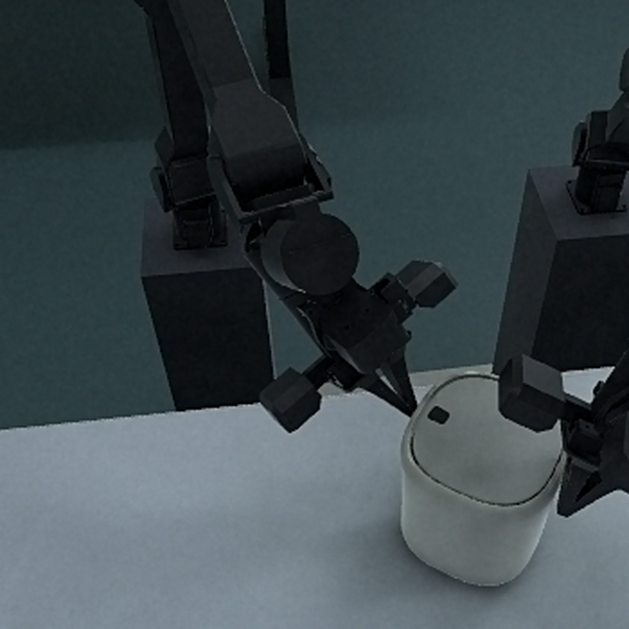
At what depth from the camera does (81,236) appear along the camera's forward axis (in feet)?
7.274

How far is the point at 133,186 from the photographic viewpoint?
92.23 inches

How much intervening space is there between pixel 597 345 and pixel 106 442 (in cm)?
69.6

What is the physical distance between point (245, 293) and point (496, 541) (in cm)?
49.1

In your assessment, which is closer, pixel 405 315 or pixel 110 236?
pixel 405 315

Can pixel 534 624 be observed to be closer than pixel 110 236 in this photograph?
Yes

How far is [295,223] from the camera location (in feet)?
1.993

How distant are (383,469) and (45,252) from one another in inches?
60.85

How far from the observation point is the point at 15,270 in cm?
214.3

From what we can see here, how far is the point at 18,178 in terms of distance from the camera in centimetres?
237.7

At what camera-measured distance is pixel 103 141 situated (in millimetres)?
2478

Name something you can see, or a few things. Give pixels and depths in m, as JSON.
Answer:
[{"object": "white trash can", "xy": [505, 559], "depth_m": 0.720}]

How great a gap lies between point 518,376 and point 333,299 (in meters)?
0.161

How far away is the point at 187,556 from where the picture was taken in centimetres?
79.4

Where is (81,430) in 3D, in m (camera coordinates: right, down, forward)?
(-0.231, 0.116, 0.892)

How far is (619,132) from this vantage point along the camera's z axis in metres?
0.908

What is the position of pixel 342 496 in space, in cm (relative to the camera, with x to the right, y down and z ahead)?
(2.7, 17.2, 82.7)
